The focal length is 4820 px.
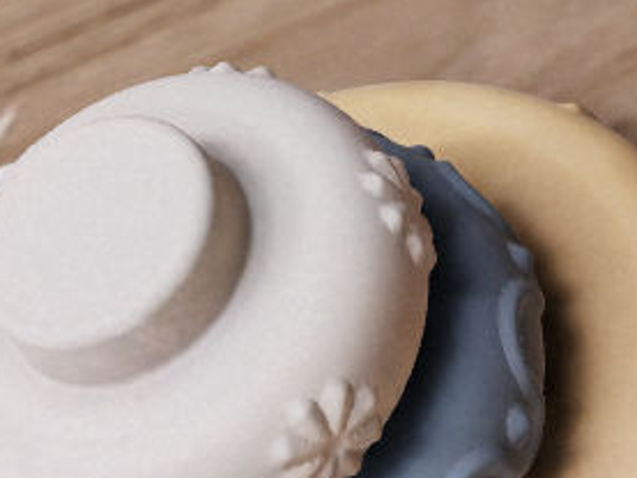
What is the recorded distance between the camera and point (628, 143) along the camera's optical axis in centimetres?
49.6

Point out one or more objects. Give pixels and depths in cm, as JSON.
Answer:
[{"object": "small beige disk", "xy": [109, 378], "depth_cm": 45.4}]

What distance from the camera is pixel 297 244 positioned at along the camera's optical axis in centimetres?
45.5

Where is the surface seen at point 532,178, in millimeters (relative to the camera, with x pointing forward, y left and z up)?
(494, -22, 6)

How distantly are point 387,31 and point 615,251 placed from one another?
62 mm

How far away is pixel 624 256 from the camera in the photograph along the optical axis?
48.4cm

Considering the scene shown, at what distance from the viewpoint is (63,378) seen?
0.46 metres

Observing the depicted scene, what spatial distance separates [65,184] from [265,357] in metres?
0.03

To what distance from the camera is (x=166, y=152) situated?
456 millimetres

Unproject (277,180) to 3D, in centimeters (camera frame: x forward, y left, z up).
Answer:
(46.0, 0.4, 0.6)

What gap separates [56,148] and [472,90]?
0.06 metres

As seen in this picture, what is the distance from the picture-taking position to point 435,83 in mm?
509

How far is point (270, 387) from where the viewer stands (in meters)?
0.45

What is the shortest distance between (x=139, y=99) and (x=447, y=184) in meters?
0.03

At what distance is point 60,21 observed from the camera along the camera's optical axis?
0.56 m
